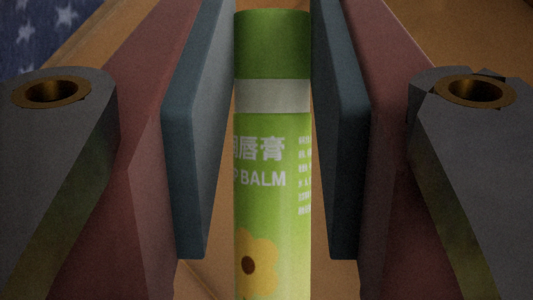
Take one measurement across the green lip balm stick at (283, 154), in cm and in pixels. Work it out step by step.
Real size: about 1.5 cm
Opposite edges: (233, 154), (311, 154)
Size in the image = 311 - 233 = 78 px
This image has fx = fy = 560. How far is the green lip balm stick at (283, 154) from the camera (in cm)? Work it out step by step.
Depth = focal length * real size / size in the image = 560 * 1.5 / 78 = 10.8 cm
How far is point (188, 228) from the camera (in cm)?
6.1
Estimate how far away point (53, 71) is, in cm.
4.7
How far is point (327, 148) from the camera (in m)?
0.066
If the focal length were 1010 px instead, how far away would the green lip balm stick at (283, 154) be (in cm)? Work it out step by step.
Depth = focal length * real size / size in the image = 1010 * 1.5 / 78 = 19.4 cm
